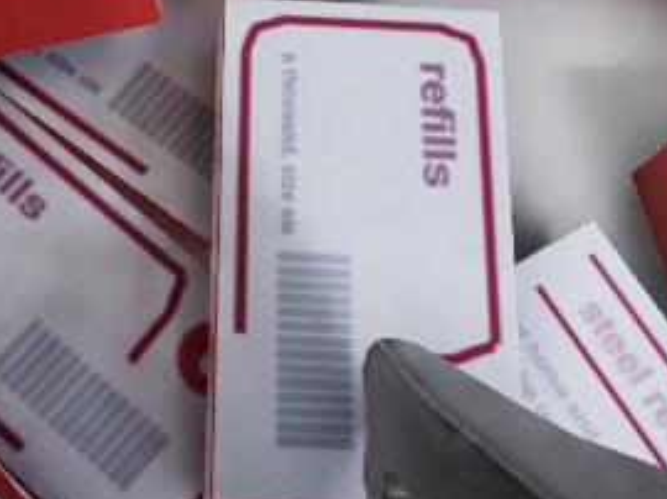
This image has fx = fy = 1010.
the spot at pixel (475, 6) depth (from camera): 17.0 cm
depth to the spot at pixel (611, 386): 13.9 cm
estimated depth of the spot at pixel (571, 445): 7.4 cm
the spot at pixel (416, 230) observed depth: 12.7 cm
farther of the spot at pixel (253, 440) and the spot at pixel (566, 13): the spot at pixel (566, 13)
